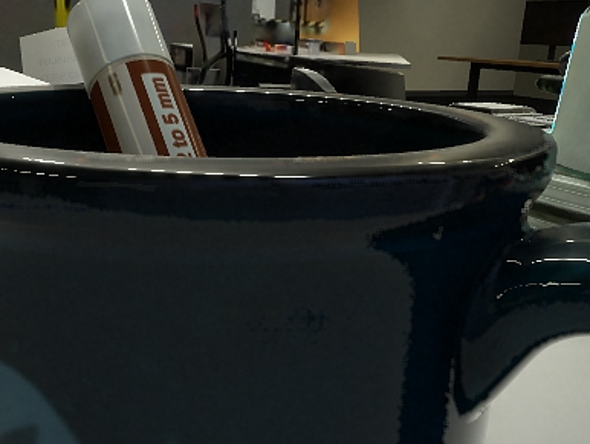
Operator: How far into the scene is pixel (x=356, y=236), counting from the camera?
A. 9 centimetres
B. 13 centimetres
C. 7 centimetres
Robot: C.
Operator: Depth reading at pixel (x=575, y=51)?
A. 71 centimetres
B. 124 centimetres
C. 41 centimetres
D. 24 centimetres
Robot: C.
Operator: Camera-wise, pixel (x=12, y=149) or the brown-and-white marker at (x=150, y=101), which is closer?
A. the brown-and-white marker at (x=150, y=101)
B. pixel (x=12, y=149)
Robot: B.
